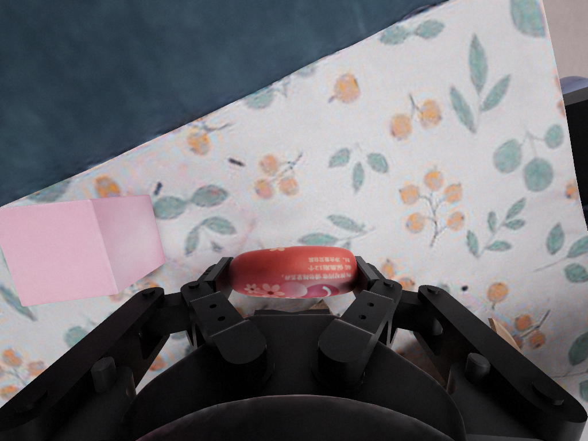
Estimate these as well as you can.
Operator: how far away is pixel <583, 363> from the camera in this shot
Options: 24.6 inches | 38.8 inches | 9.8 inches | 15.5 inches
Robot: 9.8 inches
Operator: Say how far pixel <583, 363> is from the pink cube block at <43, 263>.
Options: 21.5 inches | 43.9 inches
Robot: 21.5 inches
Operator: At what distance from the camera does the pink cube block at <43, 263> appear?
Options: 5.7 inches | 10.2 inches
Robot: 5.7 inches
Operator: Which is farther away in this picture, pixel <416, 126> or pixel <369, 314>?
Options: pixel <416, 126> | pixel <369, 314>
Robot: pixel <416, 126>
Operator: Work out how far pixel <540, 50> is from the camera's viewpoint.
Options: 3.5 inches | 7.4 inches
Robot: 7.4 inches
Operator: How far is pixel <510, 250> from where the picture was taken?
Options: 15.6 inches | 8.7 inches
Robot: 8.7 inches
